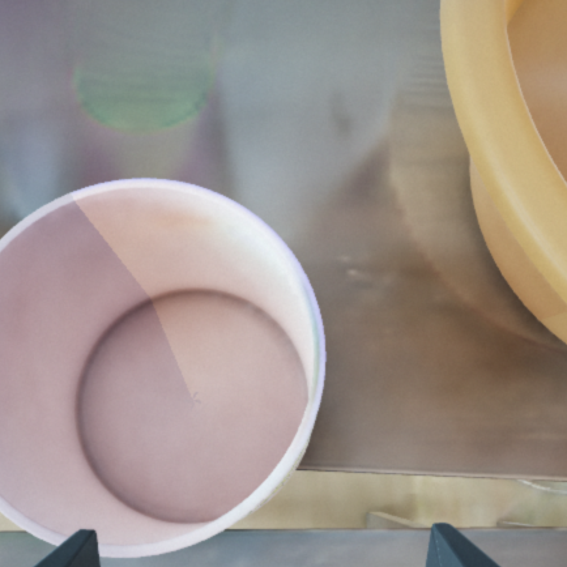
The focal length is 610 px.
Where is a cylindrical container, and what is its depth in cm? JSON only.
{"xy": [177, 384], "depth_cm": 28.1}
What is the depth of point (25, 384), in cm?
21.2
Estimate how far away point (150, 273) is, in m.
0.256
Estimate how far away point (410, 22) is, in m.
0.339
